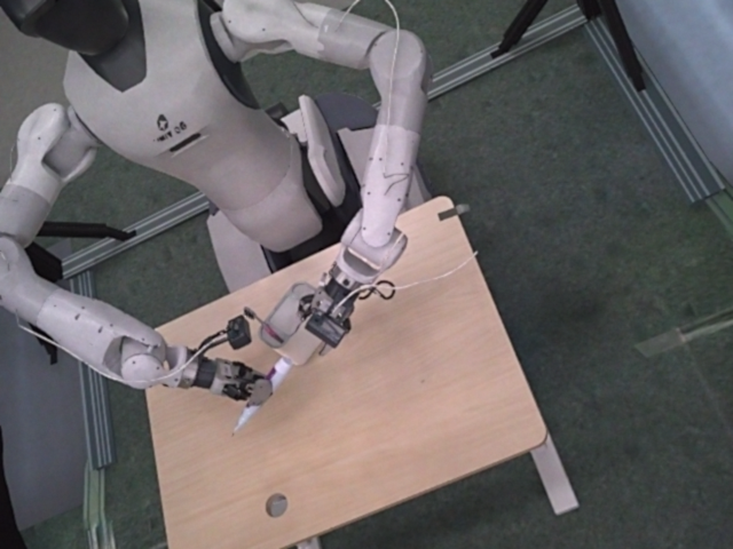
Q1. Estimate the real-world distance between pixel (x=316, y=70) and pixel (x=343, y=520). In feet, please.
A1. 6

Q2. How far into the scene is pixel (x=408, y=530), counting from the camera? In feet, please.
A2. 7

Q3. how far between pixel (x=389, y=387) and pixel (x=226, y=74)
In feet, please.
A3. 2

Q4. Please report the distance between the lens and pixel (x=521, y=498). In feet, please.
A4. 7

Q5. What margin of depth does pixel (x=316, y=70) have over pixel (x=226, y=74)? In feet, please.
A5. 5

